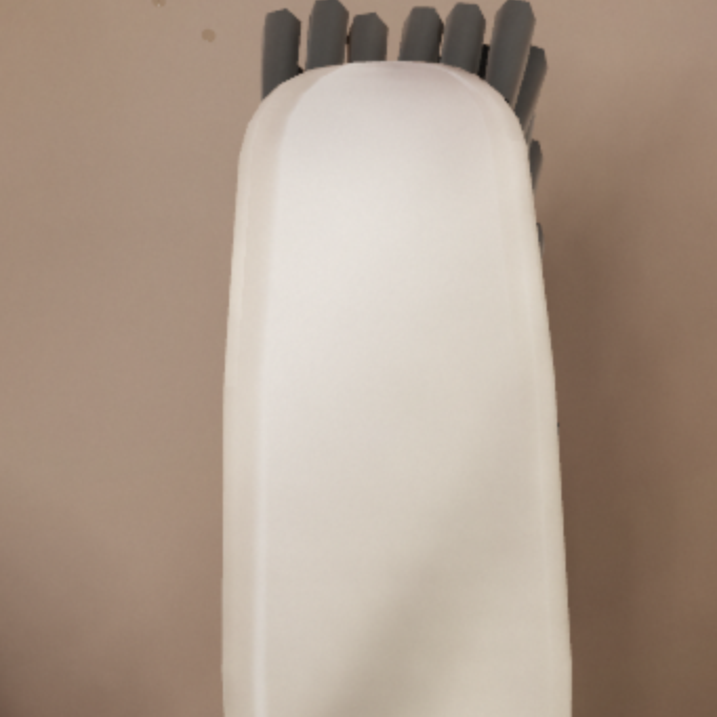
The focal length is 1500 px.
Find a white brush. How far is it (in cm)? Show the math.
Position in the image: (339, 198)
Endpoints: (222, 408), (556, 408)
Apparent span = 556 - 222 = 334 px
Physical span ≈ 3.4 cm
Distance = focal length * physical span / apparent span = 1500 * 3.4 / 334 = 15.3 cm
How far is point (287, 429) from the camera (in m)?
0.153
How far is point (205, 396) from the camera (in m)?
0.276
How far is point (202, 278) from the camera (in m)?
0.278
